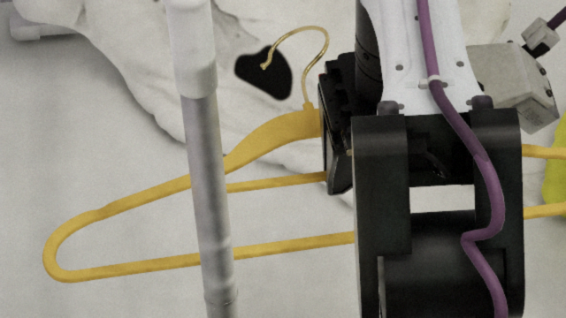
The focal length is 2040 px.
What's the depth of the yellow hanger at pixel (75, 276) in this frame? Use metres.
Looks like 1.41 m.

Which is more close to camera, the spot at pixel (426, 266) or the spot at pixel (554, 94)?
Pretty sure it's the spot at pixel (426, 266).

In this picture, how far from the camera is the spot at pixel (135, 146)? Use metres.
Estimated at 1.77 m.

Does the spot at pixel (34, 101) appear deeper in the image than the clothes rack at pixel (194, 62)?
yes

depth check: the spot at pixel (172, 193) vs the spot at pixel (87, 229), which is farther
The spot at pixel (87, 229) is farther.

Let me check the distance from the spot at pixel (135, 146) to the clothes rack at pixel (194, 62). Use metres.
I'd say 0.59 m.

